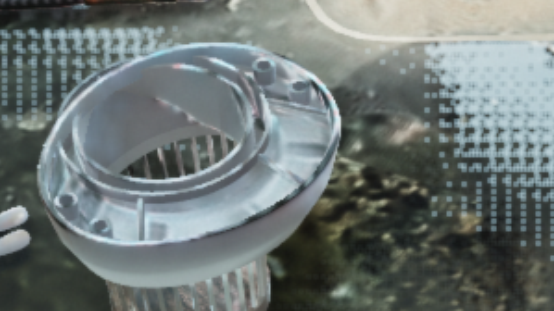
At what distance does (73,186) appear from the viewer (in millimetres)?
1048

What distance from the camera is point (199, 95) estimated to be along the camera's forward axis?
1086 millimetres

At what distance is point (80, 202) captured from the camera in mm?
1043

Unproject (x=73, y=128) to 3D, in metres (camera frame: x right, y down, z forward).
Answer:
(-0.060, -0.008, 1.062)

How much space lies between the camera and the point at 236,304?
1092mm

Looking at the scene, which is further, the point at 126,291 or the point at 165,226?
the point at 126,291

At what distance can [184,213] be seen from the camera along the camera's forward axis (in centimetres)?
103.6

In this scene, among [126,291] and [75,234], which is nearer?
[75,234]

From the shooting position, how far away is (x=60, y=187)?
3.438ft

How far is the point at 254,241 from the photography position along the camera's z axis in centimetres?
103.2

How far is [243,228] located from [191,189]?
0.024m

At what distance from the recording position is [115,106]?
1.082 meters

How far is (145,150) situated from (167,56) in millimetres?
30

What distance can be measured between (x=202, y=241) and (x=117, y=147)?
0.074m

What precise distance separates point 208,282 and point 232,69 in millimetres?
64

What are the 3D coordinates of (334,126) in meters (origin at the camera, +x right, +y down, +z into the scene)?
(0.017, -0.008, 1.052)
